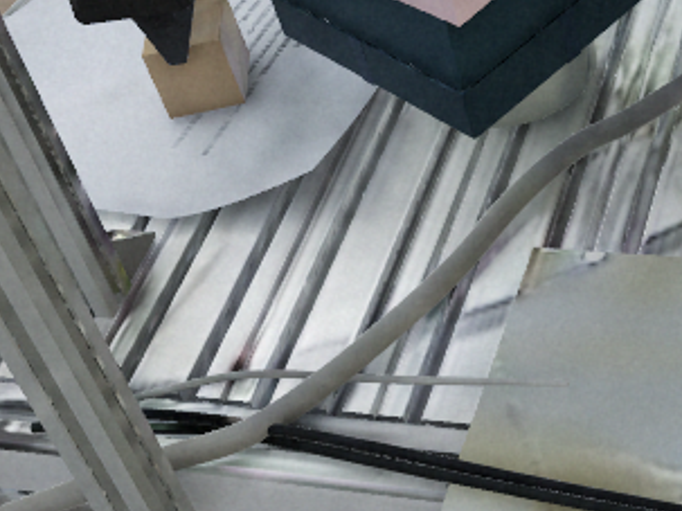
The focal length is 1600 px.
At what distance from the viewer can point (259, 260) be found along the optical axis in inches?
34.58

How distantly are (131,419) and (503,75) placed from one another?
9.65 inches

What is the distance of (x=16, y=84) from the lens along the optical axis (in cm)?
77.5

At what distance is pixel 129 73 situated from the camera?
1012 millimetres

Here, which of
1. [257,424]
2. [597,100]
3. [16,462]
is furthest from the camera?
[597,100]

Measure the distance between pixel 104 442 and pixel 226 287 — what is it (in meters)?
0.164

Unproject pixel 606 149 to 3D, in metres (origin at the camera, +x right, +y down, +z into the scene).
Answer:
(0.142, -0.057, 0.854)

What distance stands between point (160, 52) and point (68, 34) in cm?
18.0

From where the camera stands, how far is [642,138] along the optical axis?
0.853 metres

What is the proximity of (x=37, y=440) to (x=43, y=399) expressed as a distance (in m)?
0.119

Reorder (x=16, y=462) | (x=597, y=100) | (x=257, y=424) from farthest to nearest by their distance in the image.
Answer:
(x=597, y=100)
(x=16, y=462)
(x=257, y=424)

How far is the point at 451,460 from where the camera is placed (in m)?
0.722

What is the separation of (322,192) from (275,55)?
12.8 centimetres

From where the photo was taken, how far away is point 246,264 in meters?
0.864

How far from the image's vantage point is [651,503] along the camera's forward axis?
0.679 meters

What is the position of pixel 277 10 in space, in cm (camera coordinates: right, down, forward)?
(-3.4, -13.4, 87.6)

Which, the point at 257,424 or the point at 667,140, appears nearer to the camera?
the point at 257,424

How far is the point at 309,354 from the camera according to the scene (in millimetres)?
803

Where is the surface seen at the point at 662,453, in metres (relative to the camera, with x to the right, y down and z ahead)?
(0.141, 0.087, 0.700)

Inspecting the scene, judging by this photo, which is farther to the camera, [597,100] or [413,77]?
[597,100]

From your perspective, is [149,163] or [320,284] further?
[149,163]

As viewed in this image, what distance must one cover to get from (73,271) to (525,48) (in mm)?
261

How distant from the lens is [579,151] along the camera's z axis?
842 millimetres
